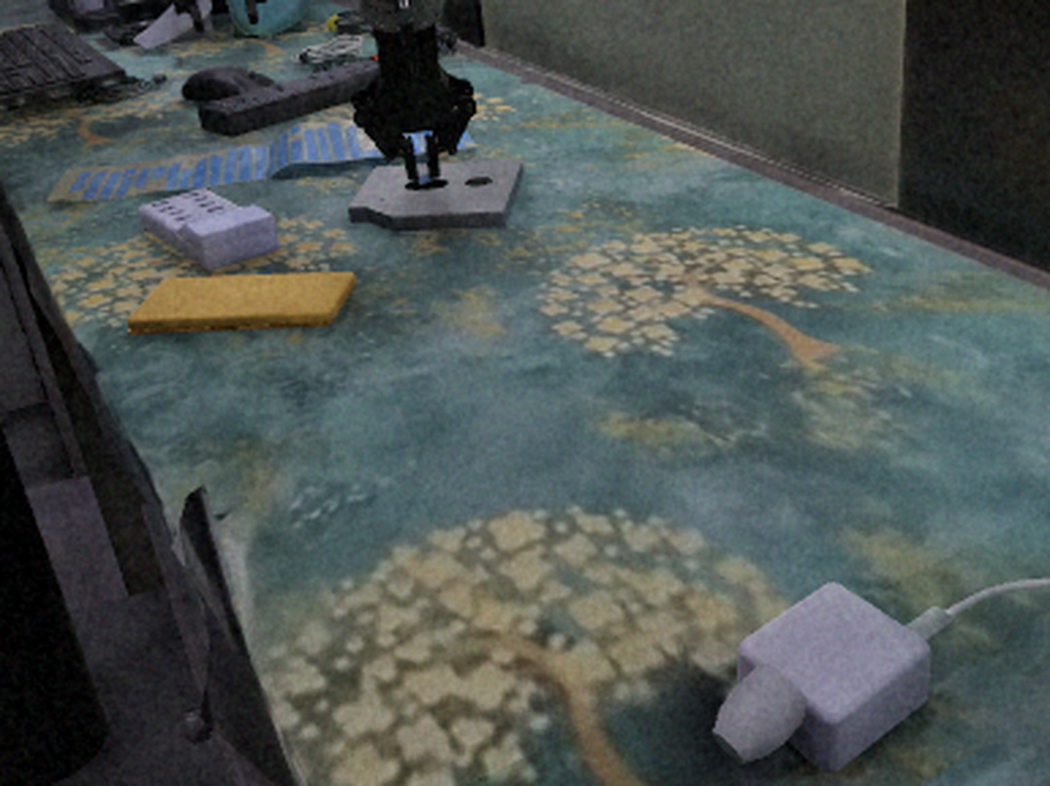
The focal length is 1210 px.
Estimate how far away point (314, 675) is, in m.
0.489
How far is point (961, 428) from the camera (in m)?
0.625
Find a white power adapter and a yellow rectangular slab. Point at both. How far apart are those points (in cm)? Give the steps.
White power adapter: pixel (792, 694), depth: about 41.8 cm
Yellow rectangular slab: pixel (278, 303), depth: about 79.4 cm
Offset in the image plane: about 33.3 cm
Depth offset = 79.4 - 41.8 = 37.6 cm
Total distance = sqrt(offset in the image plane^2 + depth offset^2) = sqrt(33.3^2 + 37.6^2) = 50.2 cm
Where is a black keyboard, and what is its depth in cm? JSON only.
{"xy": [17, 66], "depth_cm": 142.0}
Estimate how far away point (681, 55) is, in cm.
111.0
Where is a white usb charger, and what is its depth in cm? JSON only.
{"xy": [213, 237], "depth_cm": 87.0}
